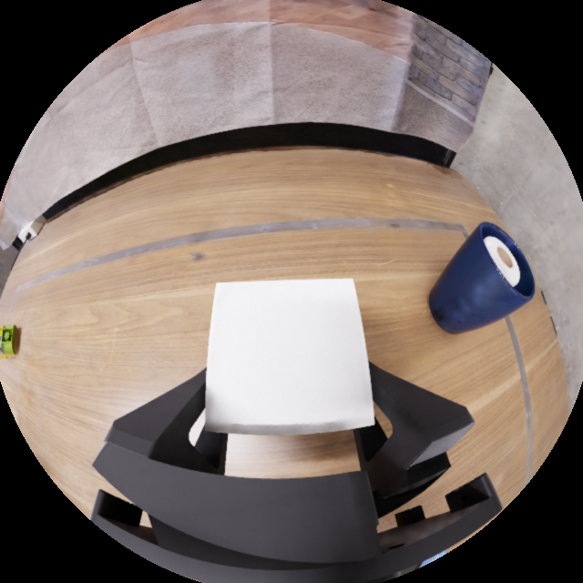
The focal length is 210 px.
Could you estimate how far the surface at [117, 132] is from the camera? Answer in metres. 0.217 metres
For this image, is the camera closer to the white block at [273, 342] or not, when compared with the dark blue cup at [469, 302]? yep
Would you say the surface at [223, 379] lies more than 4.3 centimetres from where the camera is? yep
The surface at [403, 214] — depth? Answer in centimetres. 27.5 centimetres
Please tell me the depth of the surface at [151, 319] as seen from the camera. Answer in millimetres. 189 millimetres
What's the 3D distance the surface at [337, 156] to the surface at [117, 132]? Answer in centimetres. 44.8 centimetres
